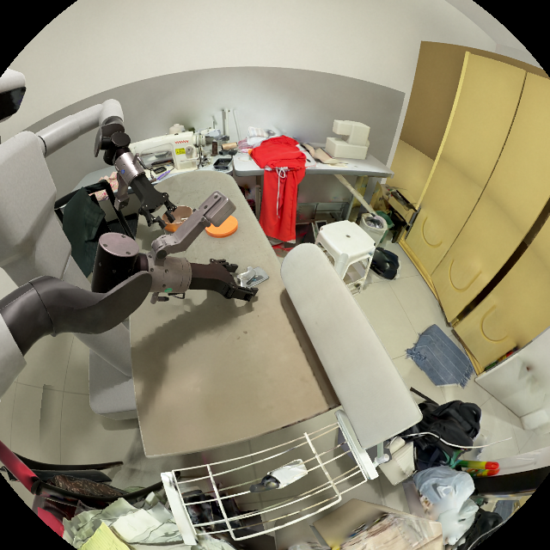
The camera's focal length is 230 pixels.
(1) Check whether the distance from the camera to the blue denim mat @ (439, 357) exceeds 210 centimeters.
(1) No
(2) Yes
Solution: 1
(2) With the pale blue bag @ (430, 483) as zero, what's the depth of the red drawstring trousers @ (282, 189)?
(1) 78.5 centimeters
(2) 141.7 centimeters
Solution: 1
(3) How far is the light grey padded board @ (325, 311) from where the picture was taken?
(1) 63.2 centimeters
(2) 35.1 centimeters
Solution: 2
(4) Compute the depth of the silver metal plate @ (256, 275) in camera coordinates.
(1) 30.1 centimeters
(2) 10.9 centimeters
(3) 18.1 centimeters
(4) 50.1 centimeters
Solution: 4
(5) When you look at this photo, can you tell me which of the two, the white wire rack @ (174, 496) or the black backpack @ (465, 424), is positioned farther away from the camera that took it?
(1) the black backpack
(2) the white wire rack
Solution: 1
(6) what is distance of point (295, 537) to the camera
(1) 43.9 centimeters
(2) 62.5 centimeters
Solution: 1
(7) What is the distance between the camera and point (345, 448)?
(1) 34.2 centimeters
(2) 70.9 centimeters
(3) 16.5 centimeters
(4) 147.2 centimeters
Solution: 2
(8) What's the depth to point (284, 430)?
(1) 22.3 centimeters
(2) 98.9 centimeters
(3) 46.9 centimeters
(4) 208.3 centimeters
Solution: 2
